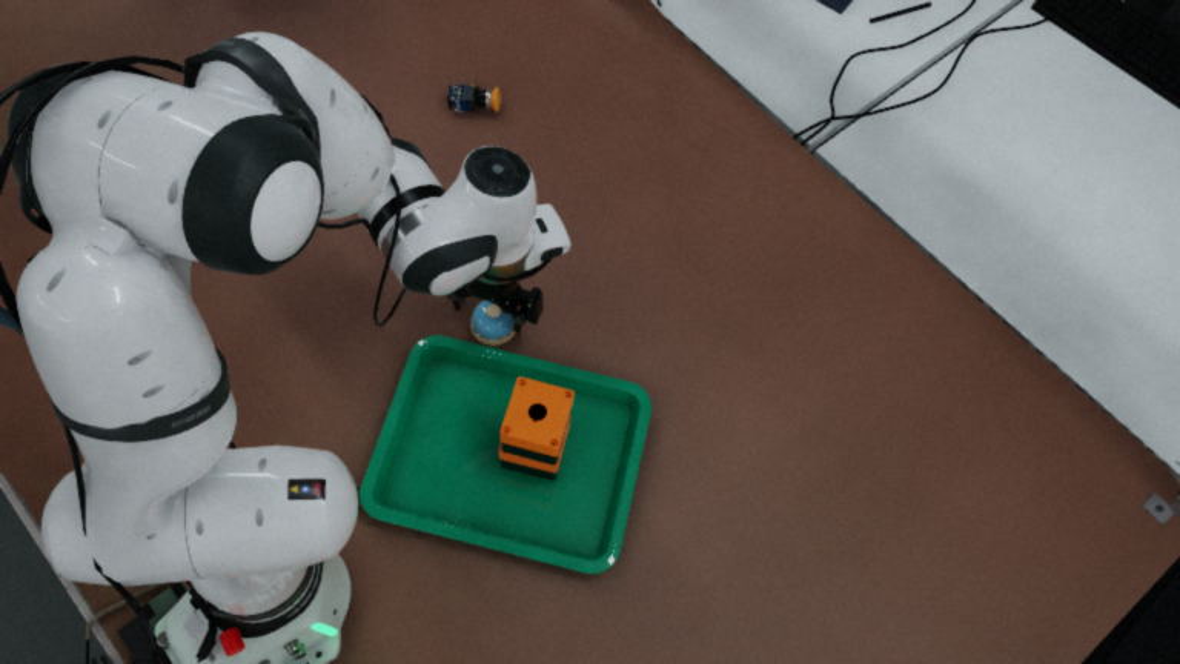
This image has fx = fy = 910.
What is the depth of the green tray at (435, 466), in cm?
118.2
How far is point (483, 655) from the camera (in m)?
1.099
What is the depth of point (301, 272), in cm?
131.7
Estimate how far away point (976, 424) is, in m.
1.279
